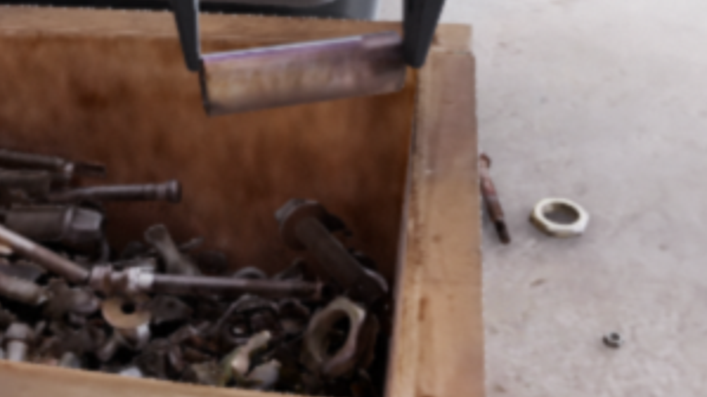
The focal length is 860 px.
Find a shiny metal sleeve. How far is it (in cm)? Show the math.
Position in the image: (280, 72)
Edge pixels: (201, 86), (404, 61)
Apparent size = √((404 - 201)² + (86 - 61)²) = 205 px
Real size ≈ 6.3 cm
Depth = focal length × real size / apparent size = 860 × 6.3 / 205 = 26.4 cm
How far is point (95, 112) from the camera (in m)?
0.398
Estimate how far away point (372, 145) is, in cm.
38.5
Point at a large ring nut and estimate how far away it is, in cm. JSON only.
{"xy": [580, 225], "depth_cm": 56.7}
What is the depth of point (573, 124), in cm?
67.2
